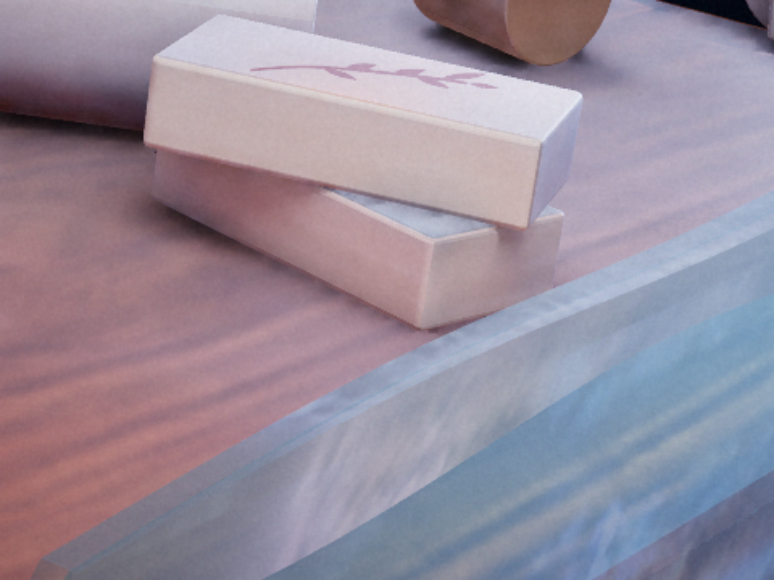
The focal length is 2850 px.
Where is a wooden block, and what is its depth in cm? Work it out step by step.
Pixel: (260, 108)
Edges: (150, 74), (570, 166)
Size in pixels = sqrt((570 - 150)^2 + (166 - 74)^2) = 430 px
True size ≈ 6.4 cm
Depth = focal length * true size / size in pixels = 2850 * 6.4 / 430 = 42.4 cm
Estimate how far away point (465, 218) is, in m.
0.42
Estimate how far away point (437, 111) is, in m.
0.42
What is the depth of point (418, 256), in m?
0.41
